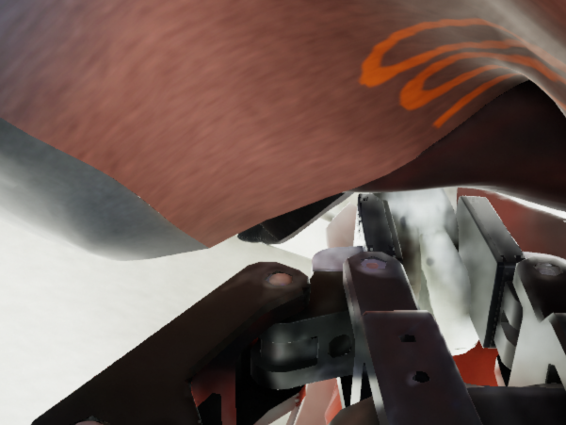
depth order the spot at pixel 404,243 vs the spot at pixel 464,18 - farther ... spot at pixel 404,243
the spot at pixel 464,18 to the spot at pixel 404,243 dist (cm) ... 7.0
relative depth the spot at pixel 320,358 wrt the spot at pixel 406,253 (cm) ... -3.0
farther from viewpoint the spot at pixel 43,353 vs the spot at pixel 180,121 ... spot at pixel 43,353
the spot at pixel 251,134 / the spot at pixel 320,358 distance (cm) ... 4.8
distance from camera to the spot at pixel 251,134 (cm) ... 13.7
